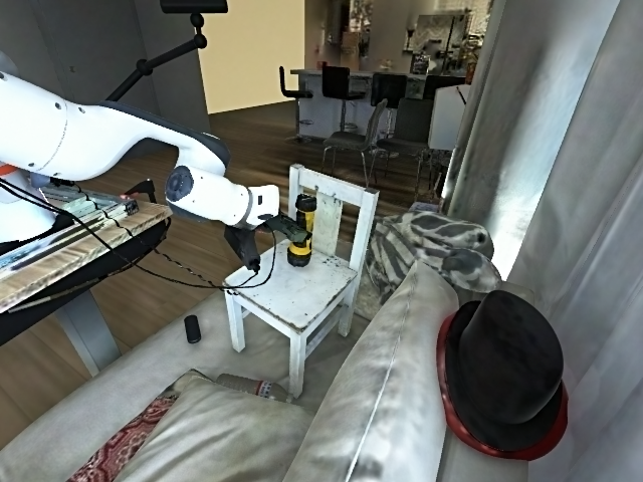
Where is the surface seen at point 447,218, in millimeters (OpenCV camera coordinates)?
(391, -70, 929)

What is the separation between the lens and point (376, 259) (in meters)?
0.957

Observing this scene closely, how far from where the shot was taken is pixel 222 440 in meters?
0.548

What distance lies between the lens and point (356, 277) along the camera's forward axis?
2.827ft

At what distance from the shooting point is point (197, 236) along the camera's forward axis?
2.243m

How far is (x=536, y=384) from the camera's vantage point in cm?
38.7

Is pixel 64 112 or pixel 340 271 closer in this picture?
pixel 64 112

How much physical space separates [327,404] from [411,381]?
0.156 m

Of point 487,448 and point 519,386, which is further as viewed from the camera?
point 487,448

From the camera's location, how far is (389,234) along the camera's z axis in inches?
38.15

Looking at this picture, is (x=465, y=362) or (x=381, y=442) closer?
(x=381, y=442)

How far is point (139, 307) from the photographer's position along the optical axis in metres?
1.610

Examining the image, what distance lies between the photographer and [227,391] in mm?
682

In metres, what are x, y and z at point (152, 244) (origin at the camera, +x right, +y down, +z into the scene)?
(-0.545, 0.011, 0.964)

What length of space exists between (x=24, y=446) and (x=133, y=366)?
236mm

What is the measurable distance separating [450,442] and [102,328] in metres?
1.008

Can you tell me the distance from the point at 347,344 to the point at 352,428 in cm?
56.6
